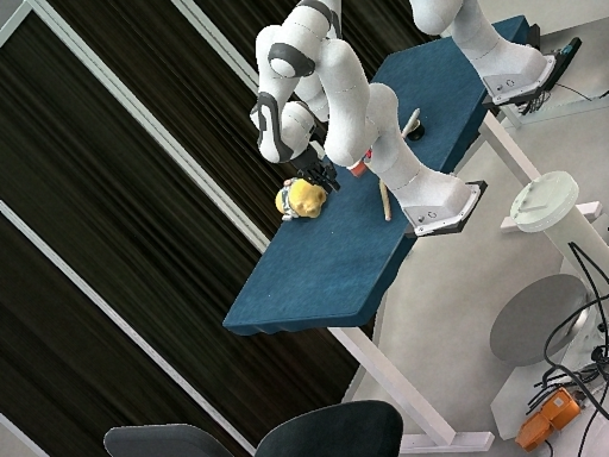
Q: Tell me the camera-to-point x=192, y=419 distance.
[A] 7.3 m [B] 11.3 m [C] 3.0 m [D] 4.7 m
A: [D] 4.7 m
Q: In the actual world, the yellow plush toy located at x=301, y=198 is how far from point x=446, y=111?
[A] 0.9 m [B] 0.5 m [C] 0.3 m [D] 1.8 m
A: [B] 0.5 m
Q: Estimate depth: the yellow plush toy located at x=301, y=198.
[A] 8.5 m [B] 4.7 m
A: [B] 4.7 m
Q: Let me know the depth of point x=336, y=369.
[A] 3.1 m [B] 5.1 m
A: [B] 5.1 m
